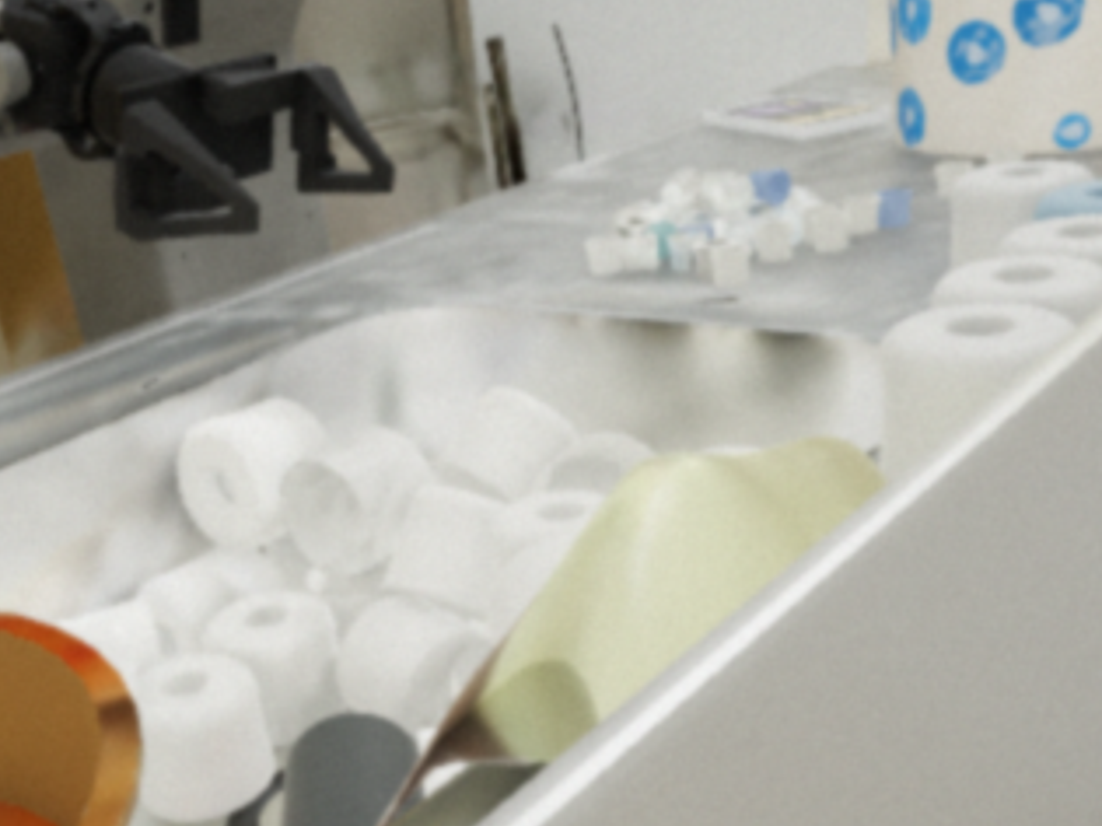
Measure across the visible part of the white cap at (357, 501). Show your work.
Physical size ≈ 7.4 cm
Edges: (290, 538), (427, 465)
Size in pixels = sqrt((427 - 290)^2 + (538 - 465)^2) = 155 px
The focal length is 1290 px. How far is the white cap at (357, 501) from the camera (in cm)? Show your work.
Depth = focal length * physical size / size in pixels = 1290 * 7.4 / 155 = 61.6 cm
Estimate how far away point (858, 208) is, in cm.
69.1
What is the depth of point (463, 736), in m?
0.284
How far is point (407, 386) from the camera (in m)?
0.718
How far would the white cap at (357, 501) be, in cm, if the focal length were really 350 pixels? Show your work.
Depth = focal length * physical size / size in pixels = 350 * 7.4 / 155 = 16.7 cm
